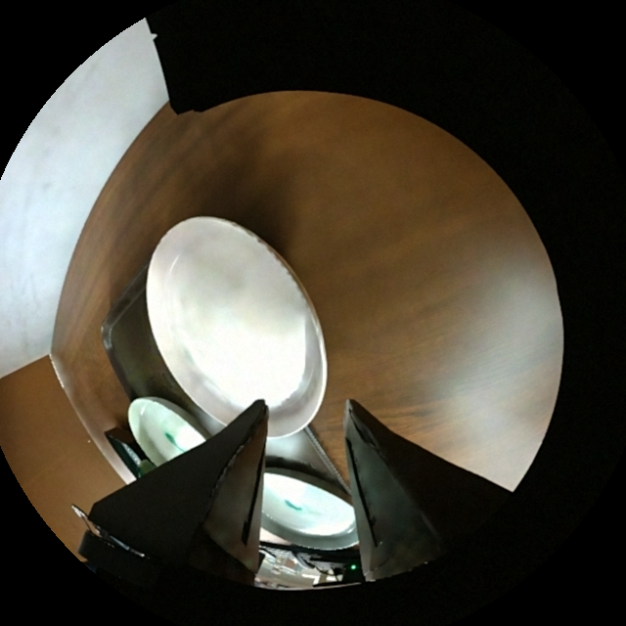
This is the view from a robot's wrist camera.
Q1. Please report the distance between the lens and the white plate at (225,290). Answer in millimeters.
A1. 165

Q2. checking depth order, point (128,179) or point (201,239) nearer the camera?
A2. point (201,239)

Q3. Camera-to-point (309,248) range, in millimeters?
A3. 163

